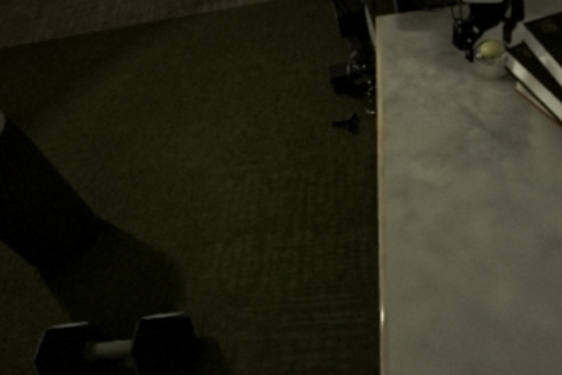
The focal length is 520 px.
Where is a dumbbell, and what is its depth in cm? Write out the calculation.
Position in the image: (65, 351)
Edge pixels: (33, 359), (195, 342)
Apparent span = sqrt((195 - 33)^2 + (359 - 342)^2) = 163 px
Actual span ≈ 35.3 cm
Distance from the camera = focal length * actual span / apparent span = 520 * 35.3 / 163 = 112.6 cm
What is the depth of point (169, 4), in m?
2.477
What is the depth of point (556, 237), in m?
0.775
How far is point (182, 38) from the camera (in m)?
2.213
